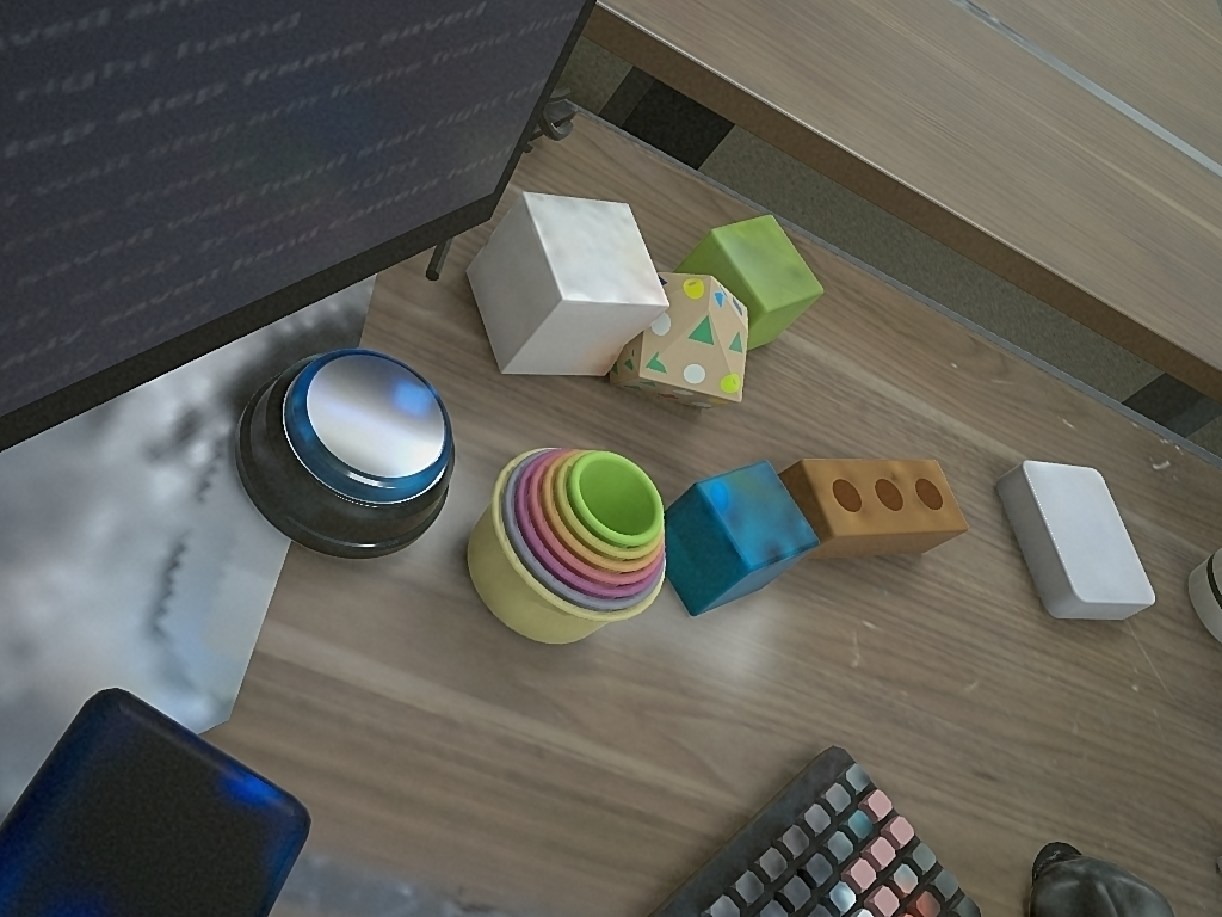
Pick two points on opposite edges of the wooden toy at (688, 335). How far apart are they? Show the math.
Actual size ≈ 6.7 cm
Endpoints: (671, 400), (704, 274)
Size in pixels = sqrt((704 - 671)^2 + (400 - 274)^2) = 130 px
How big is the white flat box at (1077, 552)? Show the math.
Actual size ≈ 10.2 cm
Endpoints: (1037, 460), (1107, 619)
Size in pixels = sqrt((1107 - 1037)^2 + (619 - 460)^2) = 174 px
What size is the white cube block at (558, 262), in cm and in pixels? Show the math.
Actual size ≈ 9.9 cm
Endpoints: (535, 193), (597, 374)
Size in pixels = sqrt((597 - 535)^2 + (374 - 193)^2) = 191 px
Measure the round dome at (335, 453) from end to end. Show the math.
Actual size ≈ 8.8 cm
Endpoints: (235, 453), (454, 453)
Size in pixels = 454 - 235 = 219 px
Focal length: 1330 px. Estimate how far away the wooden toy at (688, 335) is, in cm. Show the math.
Distance = focal length * actual size / size in pixels = 1330 * 6.7 / 130 = 68.5 cm
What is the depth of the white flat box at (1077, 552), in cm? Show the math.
Distance = focal length * actual size / size in pixels = 1330 * 10.2 / 174 = 78.0 cm
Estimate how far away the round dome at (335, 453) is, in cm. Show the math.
Distance = focal length * actual size / size in pixels = 1330 * 8.8 / 219 = 53.4 cm
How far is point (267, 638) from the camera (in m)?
0.511
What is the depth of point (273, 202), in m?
0.384
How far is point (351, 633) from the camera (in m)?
0.531
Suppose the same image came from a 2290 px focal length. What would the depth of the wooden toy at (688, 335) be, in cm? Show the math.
Distance = focal length * actual size / size in pixels = 2290 * 6.7 / 130 = 118.0 cm
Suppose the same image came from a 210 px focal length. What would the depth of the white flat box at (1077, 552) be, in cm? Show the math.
Distance = focal length * actual size / size in pixels = 210 * 10.2 / 174 = 12.3 cm
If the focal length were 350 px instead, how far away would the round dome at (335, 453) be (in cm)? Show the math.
Distance = focal length * actual size / size in pixels = 350 * 8.8 / 219 = 14.1 cm
